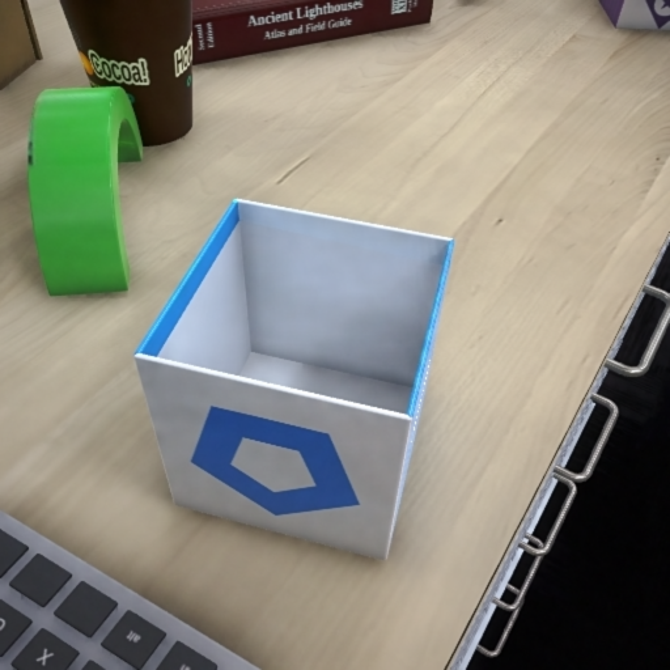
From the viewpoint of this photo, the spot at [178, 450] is 0.250 m away.
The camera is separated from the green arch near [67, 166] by 0.349 m.
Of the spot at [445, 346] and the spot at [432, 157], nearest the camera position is the spot at [445, 346].
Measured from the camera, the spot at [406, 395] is 0.324 m away.
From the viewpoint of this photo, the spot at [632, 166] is 0.474 m away.
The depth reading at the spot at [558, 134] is 0.502 m.
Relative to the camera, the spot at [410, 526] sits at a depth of 0.279 m.
